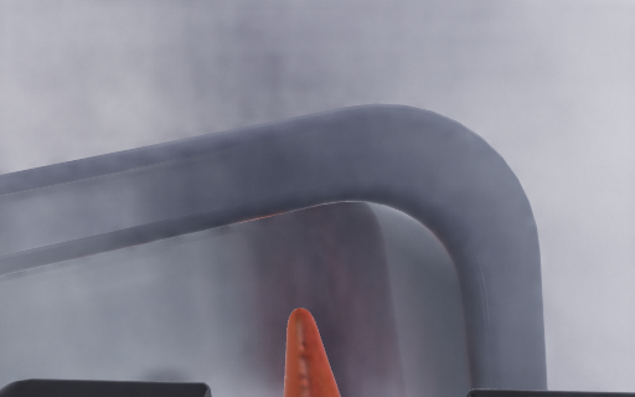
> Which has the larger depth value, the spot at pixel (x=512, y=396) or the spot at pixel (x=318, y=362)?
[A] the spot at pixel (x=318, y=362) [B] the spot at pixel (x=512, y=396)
A
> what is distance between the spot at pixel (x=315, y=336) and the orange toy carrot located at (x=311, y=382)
1.1 cm
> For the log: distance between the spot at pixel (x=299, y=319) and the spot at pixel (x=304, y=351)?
0.8 cm
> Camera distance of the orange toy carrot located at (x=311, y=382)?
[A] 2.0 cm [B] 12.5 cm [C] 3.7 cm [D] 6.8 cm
B
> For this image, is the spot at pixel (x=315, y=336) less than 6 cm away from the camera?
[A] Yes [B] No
B
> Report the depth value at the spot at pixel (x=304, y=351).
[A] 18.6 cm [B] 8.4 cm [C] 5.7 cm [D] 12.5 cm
D
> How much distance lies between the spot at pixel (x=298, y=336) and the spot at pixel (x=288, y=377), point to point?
1.2 cm
